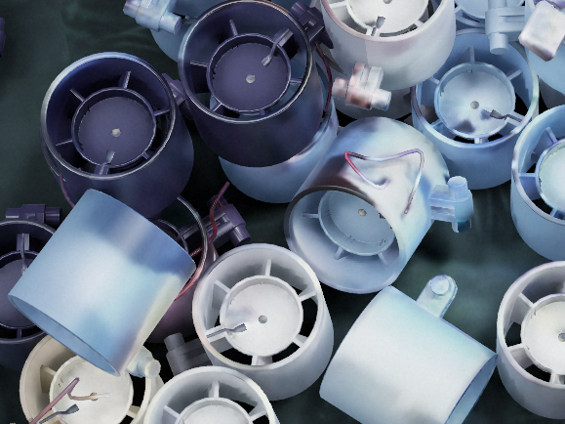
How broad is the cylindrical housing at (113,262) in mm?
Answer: 56
